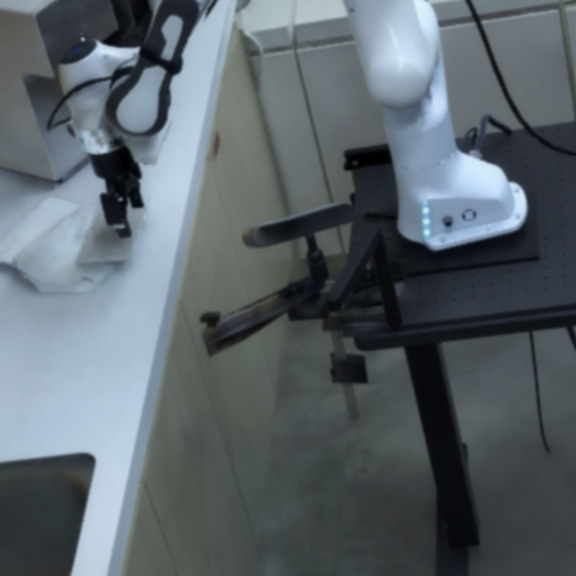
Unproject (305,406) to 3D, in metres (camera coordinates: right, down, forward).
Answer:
(0.039, 0.268, 4.107)

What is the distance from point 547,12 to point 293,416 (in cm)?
106.1

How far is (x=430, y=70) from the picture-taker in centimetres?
286.0

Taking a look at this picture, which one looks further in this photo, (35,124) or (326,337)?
(326,337)

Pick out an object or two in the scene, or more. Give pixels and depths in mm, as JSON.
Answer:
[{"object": "white cloth", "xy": [39, 256], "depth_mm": 3178}]

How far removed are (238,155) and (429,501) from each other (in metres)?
0.834

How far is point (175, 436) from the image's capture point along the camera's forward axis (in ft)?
9.959

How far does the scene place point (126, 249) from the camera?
123.17 inches

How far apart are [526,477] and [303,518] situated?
1.548 feet

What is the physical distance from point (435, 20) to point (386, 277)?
43.1cm

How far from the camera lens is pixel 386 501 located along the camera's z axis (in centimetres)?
379.3

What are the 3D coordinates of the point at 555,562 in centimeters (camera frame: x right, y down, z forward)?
(52.2, 53.6, 354.8)

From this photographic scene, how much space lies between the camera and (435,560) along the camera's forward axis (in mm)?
3622

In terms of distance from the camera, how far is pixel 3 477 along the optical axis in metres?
2.778

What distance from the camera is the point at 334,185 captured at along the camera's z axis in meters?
4.282

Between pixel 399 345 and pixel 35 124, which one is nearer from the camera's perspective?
pixel 399 345

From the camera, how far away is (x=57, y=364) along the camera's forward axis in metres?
2.953

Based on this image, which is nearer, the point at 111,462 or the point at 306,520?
the point at 111,462
